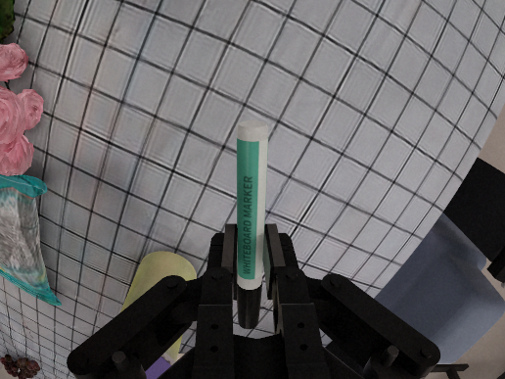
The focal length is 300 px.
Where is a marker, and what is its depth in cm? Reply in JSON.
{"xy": [249, 263], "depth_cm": 15.6}
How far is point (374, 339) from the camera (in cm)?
9.0
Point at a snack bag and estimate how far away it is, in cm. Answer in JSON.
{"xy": [10, 234], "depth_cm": 30.3}
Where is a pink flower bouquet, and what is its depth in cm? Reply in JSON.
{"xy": [2, 116], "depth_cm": 20.4}
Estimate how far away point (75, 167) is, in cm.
30.9
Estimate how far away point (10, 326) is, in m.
0.46
